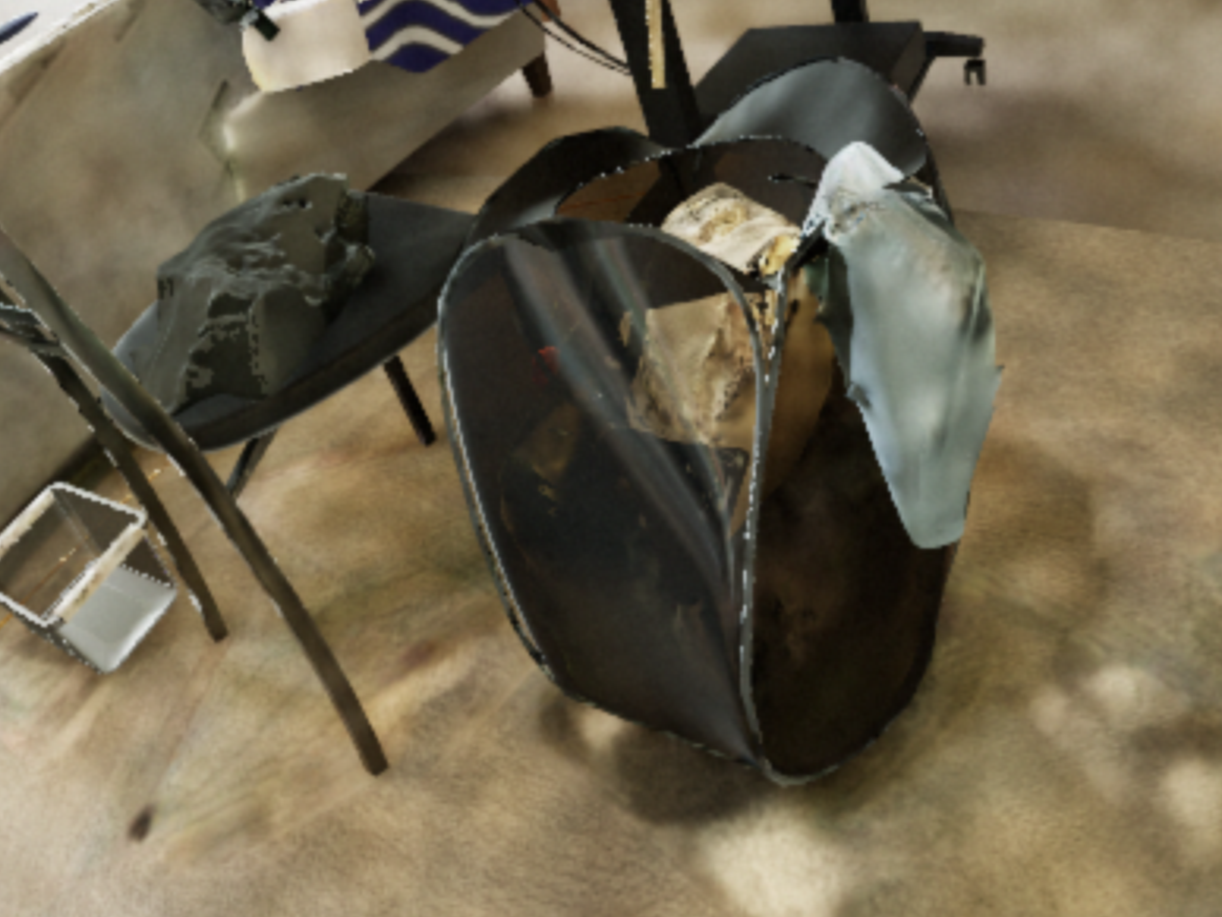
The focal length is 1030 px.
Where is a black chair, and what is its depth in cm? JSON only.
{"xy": [398, 244], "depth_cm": 111.5}
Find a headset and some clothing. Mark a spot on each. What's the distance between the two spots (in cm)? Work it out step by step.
Headset: pixel (307, 26), depth ≈ 96.7 cm
Clothing: pixel (905, 392), depth ≈ 76.6 cm
Gap in the image plane ≈ 67.2 cm
Depth gap = 96.7 − 76.6 = 20.1 cm
Total distance = √(gap in the image plane² + depth gap²) = √(67.2² + 20.1²) = 70.1 cm
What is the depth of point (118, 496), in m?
1.790
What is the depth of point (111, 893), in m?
1.108
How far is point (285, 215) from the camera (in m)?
1.045
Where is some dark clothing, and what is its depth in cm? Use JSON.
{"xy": [222, 335], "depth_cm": 95.0}
